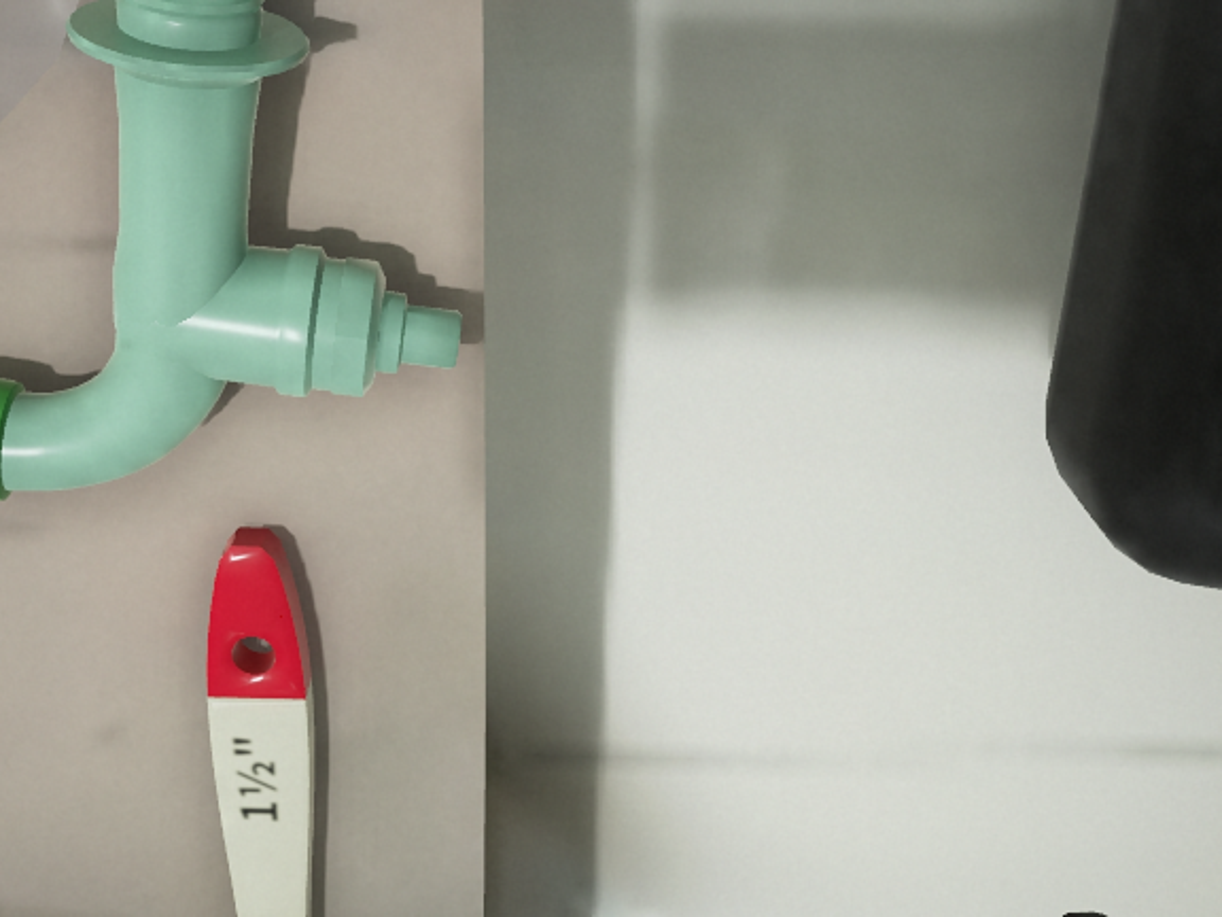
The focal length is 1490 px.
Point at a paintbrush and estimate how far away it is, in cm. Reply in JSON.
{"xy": [274, 780], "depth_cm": 27.6}
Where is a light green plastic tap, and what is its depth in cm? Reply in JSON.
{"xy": [175, 134], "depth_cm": 21.0}
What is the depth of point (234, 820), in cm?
28.0
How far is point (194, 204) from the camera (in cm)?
21.6
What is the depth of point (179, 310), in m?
0.224
